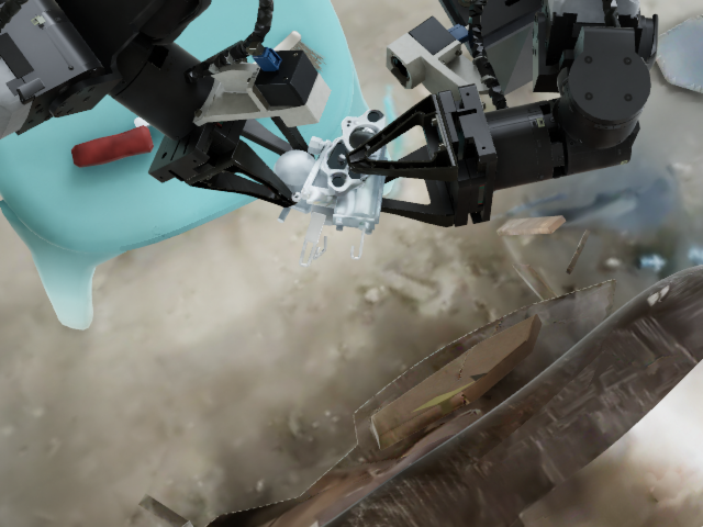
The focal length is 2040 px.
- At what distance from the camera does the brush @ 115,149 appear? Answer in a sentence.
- I'd say 5.5 ft.
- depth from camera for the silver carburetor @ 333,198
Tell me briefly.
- 4.7 ft.
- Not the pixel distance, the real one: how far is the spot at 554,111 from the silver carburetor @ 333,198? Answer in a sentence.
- They're about 0.6 ft apart.
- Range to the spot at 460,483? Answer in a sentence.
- I'd estimate 5.4 ft.
